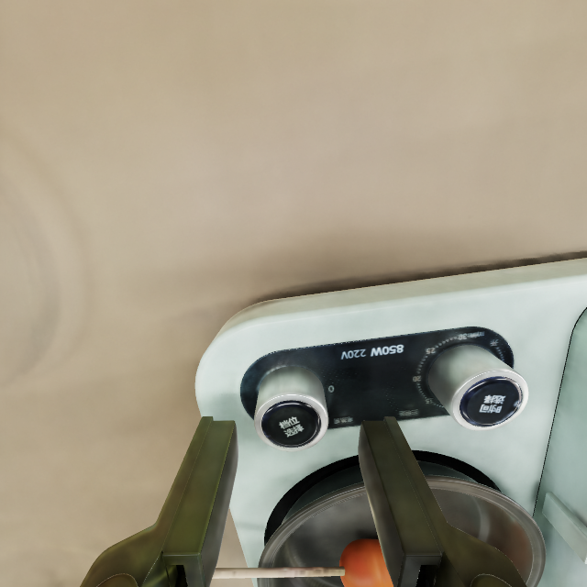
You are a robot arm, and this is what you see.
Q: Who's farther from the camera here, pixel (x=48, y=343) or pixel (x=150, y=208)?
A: pixel (x=48, y=343)
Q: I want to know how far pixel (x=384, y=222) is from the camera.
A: 15.7 cm
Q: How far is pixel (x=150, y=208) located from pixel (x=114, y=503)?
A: 26.2 cm
